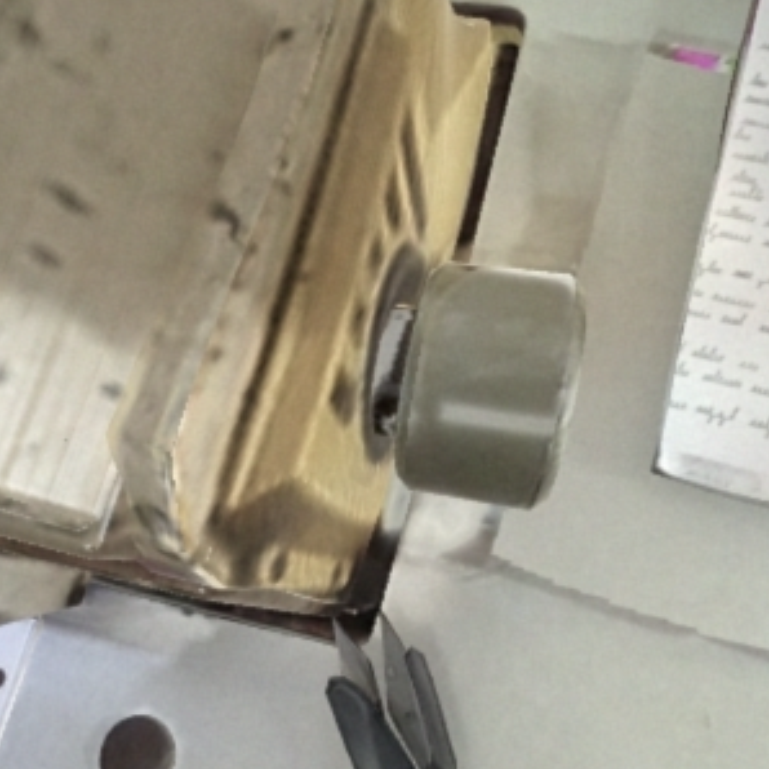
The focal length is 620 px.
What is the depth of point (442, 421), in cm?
14.3
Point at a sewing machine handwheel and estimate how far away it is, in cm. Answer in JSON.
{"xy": [470, 393], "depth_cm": 14.0}
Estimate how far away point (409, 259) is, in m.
0.179
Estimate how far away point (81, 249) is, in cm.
9.2
